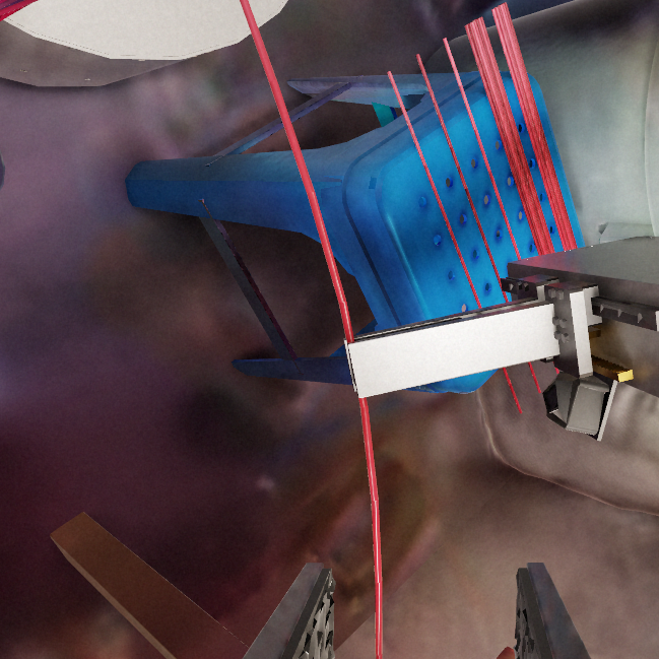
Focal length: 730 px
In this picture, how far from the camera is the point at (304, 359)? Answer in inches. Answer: 38.8
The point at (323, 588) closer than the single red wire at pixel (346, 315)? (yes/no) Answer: Yes
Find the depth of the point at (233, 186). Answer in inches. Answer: 33.8
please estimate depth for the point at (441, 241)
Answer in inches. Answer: 29.4
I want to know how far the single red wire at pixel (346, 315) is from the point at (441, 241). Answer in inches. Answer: 18.1
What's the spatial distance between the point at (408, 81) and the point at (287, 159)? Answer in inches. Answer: 8.1
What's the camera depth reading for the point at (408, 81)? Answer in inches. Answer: 35.6
